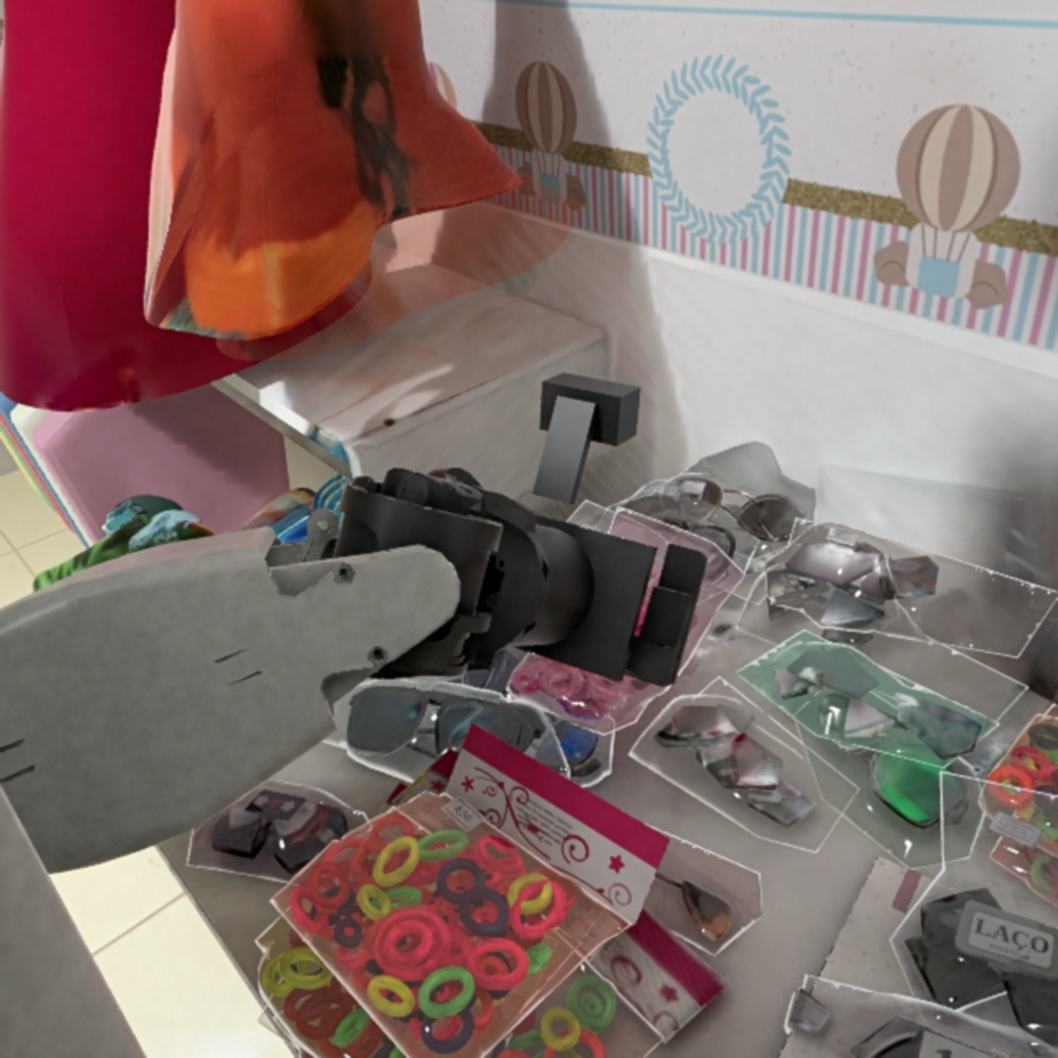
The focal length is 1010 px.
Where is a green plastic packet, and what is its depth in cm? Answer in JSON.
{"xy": [825, 675], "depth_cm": 57.1}
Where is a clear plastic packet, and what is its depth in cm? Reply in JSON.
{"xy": [784, 794], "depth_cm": 53.6}
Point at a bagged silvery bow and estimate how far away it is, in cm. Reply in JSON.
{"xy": [880, 581], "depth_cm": 60.1}
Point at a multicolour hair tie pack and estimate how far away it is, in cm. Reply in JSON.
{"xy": [488, 906], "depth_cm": 44.6}
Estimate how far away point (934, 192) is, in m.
0.55
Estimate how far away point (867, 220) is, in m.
0.59
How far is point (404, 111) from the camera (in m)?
0.55
